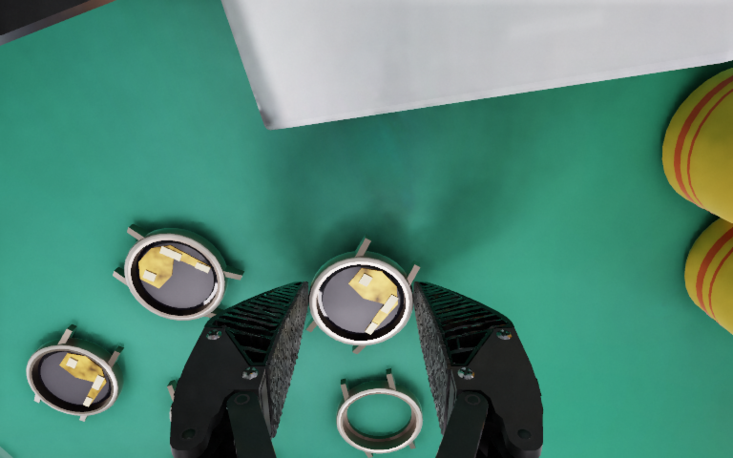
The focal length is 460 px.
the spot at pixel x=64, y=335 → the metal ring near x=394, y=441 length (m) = 0.17
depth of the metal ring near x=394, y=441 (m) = 0.25
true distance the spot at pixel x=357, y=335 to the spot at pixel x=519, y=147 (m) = 0.11
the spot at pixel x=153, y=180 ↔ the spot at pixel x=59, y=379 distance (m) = 0.12
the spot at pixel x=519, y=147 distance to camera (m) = 0.19
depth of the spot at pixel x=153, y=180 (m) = 0.20
